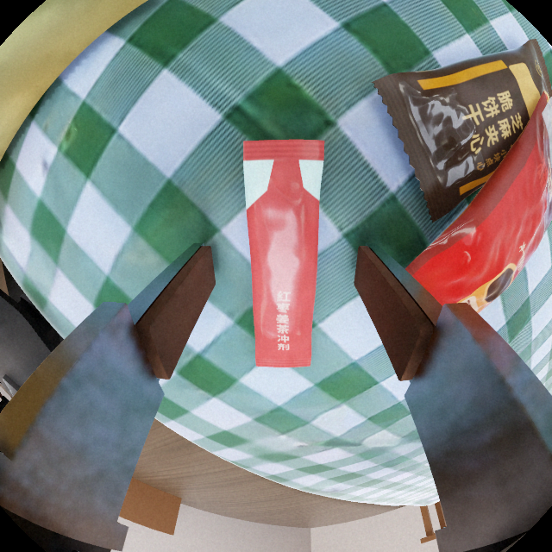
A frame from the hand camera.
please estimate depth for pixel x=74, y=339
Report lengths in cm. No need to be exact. 3 centimetres.
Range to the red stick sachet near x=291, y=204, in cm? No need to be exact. 8 centimetres.
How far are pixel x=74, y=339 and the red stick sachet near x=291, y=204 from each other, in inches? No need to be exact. 3 inches.
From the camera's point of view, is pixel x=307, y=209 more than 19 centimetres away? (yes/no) No.
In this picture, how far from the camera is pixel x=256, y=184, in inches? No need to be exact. 3 inches.
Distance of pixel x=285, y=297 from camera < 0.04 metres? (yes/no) No.
